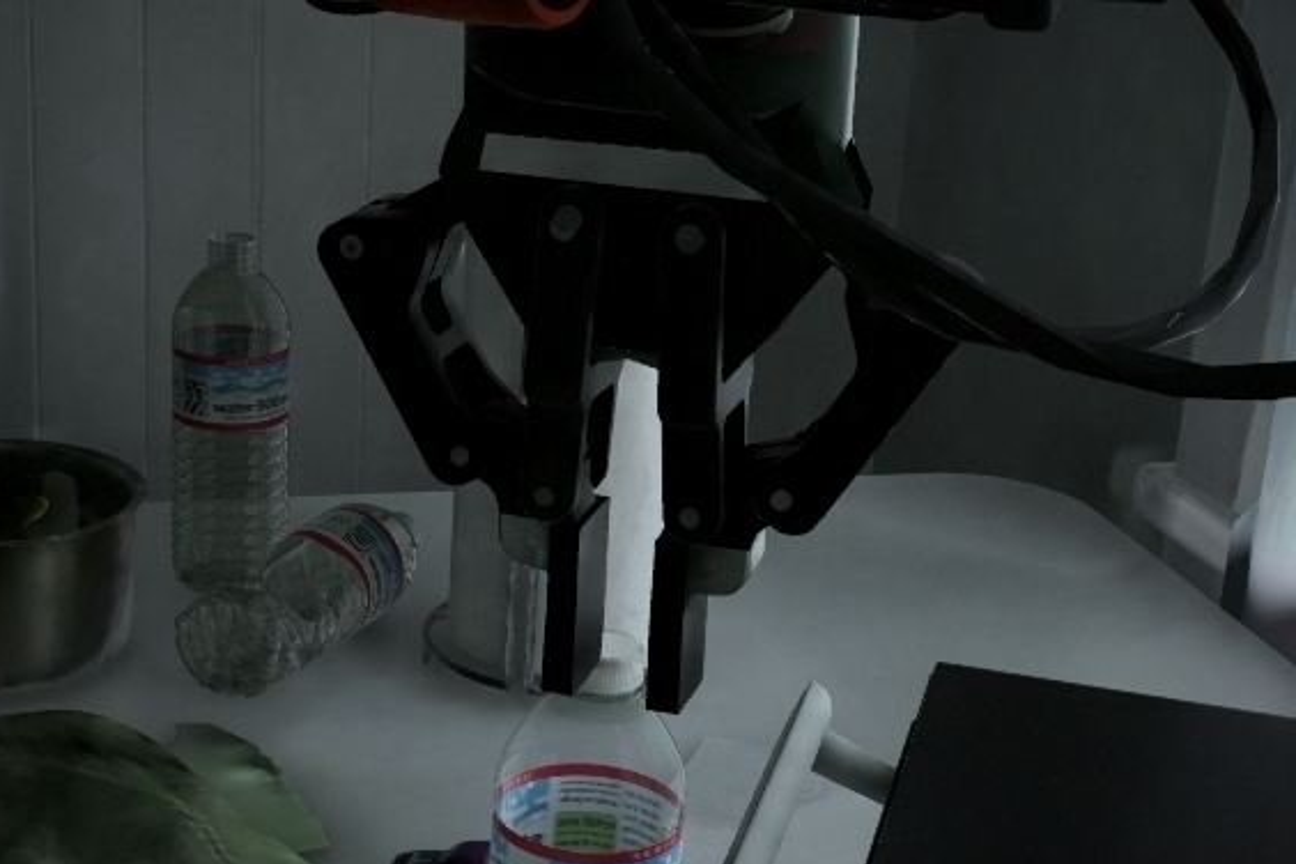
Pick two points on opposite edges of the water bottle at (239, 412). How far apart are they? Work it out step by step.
Physical size ≈ 6.1 cm
Opposite edges: (172, 412), (288, 412)
Size in pixels = 288 - 172 = 116 px
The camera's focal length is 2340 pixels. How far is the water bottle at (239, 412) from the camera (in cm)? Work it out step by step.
Distance = focal length · physical size / size in pixels = 2340 · 6.1 / 116 = 123.1 cm
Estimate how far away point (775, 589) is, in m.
1.313
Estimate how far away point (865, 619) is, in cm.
127.9
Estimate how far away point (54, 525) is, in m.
1.239
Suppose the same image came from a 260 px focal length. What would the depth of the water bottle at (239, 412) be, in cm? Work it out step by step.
Distance = focal length · physical size / size in pixels = 260 · 6.1 / 116 = 13.7 cm
